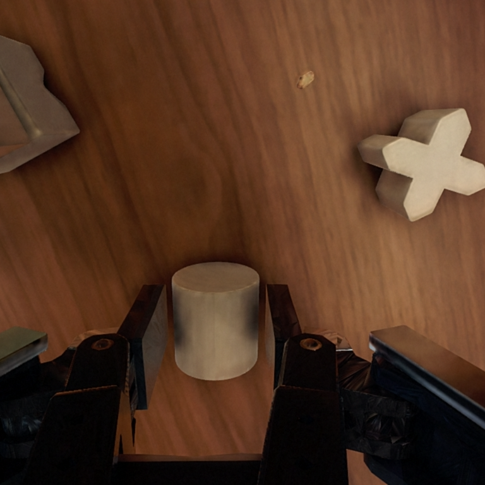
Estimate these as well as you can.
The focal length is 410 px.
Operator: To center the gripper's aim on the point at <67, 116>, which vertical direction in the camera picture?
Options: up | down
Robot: up
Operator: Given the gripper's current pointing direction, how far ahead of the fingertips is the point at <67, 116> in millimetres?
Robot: 8 mm
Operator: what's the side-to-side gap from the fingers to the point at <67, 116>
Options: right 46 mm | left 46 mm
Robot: left 46 mm
